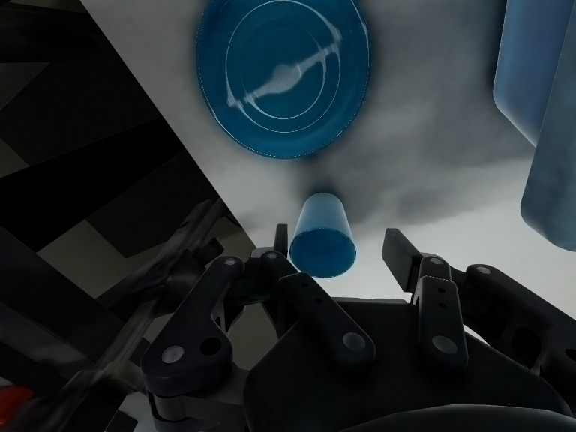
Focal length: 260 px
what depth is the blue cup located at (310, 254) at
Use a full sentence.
The blue cup located at (310, 254) sits 183 millimeters from the camera.
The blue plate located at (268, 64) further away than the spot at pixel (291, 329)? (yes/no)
yes
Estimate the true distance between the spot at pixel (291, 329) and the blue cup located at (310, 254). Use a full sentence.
The segment joining the spot at pixel (291, 329) and the blue cup located at (310, 254) has a length of 101 millimeters.
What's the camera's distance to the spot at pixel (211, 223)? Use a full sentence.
From the look of it, the spot at pixel (211, 223) is 246 millimeters from the camera.
